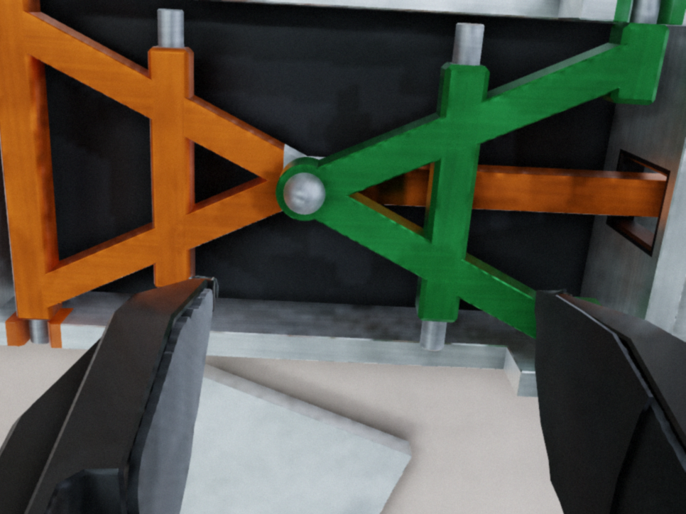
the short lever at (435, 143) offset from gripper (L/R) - 1.1 cm to the right
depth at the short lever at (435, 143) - 13.1 cm
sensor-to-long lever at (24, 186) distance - 14.6 cm
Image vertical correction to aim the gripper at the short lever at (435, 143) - Up
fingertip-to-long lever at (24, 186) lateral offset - 7.1 cm to the left
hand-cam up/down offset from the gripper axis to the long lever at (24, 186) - 0.3 cm up
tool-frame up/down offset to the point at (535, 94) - 2.5 cm up
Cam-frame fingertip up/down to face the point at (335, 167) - Up
